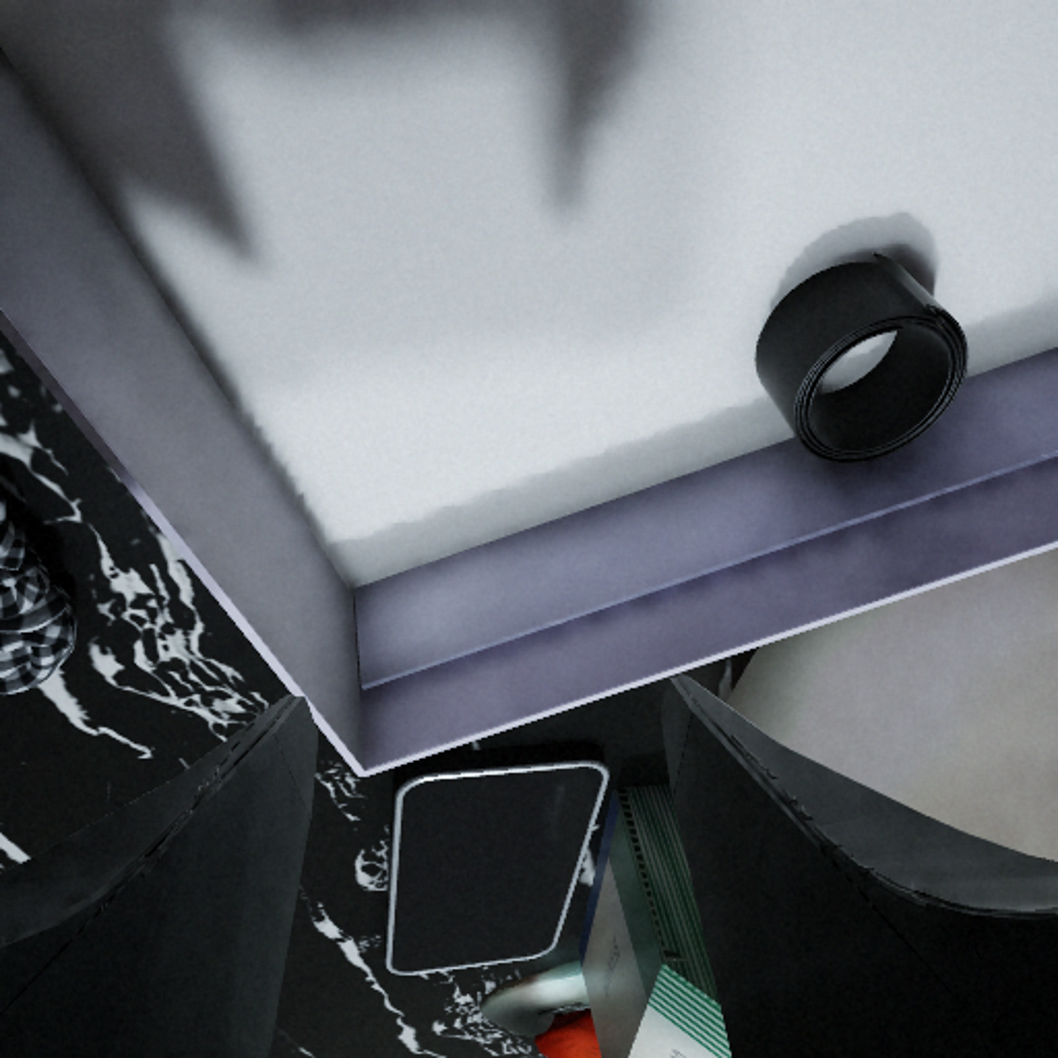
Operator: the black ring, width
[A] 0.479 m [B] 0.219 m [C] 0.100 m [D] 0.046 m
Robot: [D] 0.046 m
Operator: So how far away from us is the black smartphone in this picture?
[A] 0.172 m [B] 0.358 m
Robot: [B] 0.358 m
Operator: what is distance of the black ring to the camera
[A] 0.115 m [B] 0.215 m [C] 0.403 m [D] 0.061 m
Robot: [B] 0.215 m
